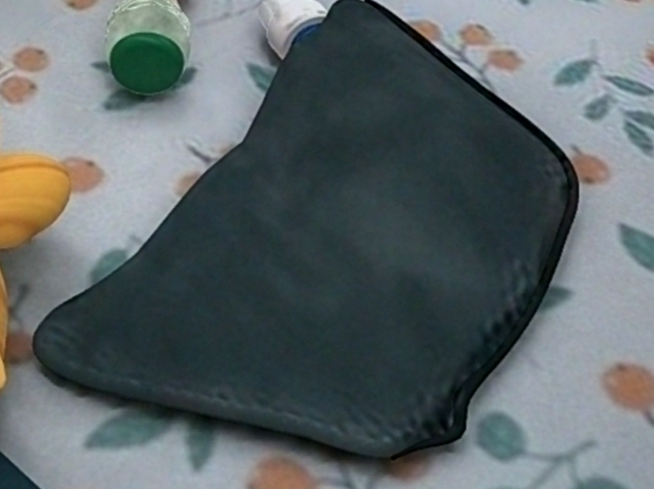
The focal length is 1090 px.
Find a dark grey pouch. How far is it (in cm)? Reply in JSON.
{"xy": [437, 213], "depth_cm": 47.3}
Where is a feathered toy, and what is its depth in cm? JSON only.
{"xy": [150, 11], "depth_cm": 54.4}
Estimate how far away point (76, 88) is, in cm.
55.8
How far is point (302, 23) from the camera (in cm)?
55.4
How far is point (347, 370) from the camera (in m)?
0.440
